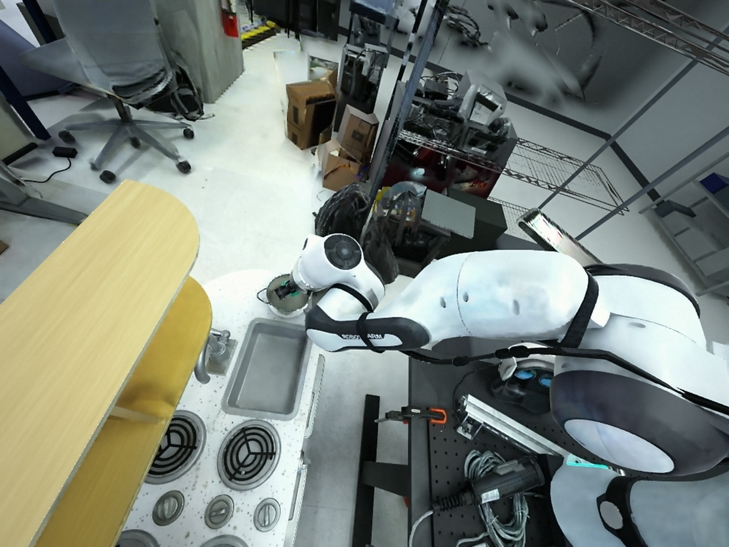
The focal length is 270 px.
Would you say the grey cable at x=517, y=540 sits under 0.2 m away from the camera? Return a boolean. False
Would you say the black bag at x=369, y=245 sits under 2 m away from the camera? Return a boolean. True
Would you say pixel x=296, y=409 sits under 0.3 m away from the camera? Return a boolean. False
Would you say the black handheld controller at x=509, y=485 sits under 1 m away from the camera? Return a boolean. True
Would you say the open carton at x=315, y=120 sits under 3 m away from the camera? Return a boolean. True
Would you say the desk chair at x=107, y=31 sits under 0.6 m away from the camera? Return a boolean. False
